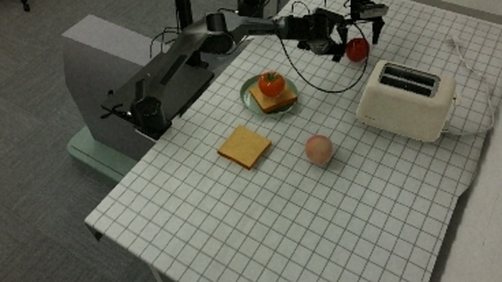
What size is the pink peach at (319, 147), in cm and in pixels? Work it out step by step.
Real span ≈ 8.0 cm
Edge pixels: (319, 135), (319, 164)
Apparent span = 164 - 135 = 29 px
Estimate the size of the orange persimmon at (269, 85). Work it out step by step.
Real span ≈ 8.1 cm
Edge pixels: (262, 93), (280, 75)
Apparent span = sqrt((280 - 262)^2 + (93 - 75)^2) = 25 px
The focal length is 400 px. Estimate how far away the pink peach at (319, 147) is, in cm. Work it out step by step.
Distance from the camera = focal length * real span / apparent span = 400 * 8.0 / 29 = 110.3 cm
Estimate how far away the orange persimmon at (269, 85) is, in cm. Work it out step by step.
Distance from the camera = focal length * real span / apparent span = 400 * 8.1 / 25 = 129.6 cm
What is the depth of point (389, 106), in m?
1.07
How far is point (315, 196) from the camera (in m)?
1.05
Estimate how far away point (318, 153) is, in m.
1.06
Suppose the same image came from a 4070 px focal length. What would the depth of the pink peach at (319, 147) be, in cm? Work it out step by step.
Distance from the camera = focal length * real span / apparent span = 4070 * 8.0 / 29 = 1122.8 cm
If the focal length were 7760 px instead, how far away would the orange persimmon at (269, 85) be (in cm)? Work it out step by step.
Distance from the camera = focal length * real span / apparent span = 7760 * 8.1 / 25 = 2514.2 cm
